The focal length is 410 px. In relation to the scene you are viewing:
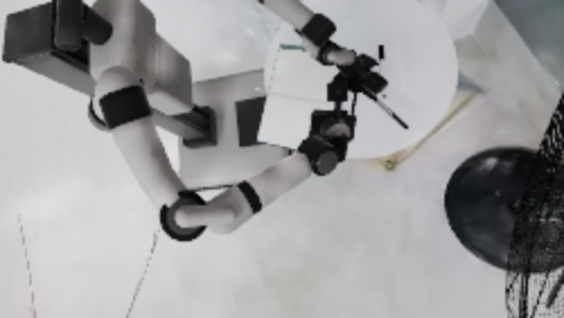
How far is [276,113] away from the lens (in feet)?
3.903

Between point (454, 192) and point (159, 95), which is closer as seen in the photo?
point (159, 95)

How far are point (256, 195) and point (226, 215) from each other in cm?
6.9

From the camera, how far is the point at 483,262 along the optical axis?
66.36 inches

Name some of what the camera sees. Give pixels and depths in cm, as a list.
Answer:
- black pedestal fan (465,213): 168.6 cm

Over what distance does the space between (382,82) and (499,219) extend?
0.921m

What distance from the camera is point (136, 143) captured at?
27.25 inches

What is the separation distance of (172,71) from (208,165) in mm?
723

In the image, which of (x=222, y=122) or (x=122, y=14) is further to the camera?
(x=222, y=122)

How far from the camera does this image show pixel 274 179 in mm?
782

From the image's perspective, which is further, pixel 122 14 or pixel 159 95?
pixel 159 95

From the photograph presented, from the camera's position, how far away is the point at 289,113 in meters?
1.182

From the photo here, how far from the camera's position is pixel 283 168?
795mm

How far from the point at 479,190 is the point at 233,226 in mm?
1206

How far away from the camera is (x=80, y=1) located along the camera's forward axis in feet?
2.186

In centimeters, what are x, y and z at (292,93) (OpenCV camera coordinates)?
(2.2, -18.8, 119.3)

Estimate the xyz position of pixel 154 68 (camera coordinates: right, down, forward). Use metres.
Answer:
(-0.284, -0.197, 0.863)

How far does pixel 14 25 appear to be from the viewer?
0.738 m
